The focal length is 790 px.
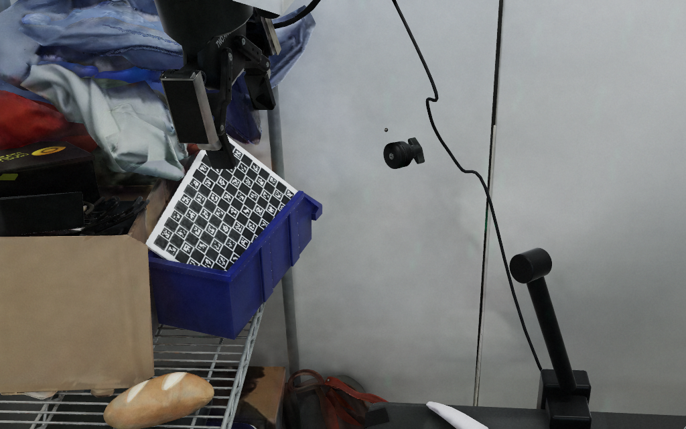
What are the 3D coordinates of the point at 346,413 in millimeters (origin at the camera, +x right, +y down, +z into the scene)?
(8, 449, 1786)

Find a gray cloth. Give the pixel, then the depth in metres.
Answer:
(104, 114), 1.229 metres

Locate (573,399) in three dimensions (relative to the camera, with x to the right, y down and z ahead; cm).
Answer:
(29.0, 23.3, 99.7)

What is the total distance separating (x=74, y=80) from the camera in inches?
51.61

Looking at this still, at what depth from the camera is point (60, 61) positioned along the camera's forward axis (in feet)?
4.443

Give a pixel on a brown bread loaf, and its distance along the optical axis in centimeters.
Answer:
(147,407), 103.2 centimeters

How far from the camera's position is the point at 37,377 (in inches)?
44.09

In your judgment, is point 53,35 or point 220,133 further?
point 53,35

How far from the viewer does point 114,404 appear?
3.404 feet

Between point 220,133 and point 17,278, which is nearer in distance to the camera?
point 220,133

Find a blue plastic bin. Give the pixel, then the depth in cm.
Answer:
(256, 267), 124.2 cm

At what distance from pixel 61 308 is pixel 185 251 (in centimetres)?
20.4

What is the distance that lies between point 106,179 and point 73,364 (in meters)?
0.335

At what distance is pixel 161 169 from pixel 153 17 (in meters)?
0.320

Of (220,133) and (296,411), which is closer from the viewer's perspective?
(220,133)

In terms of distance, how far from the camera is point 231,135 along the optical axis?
4.689 feet

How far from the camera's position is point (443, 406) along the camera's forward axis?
99.7 cm

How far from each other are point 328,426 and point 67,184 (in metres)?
0.816

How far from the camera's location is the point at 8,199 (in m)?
1.149

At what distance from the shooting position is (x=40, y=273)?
1.112 m
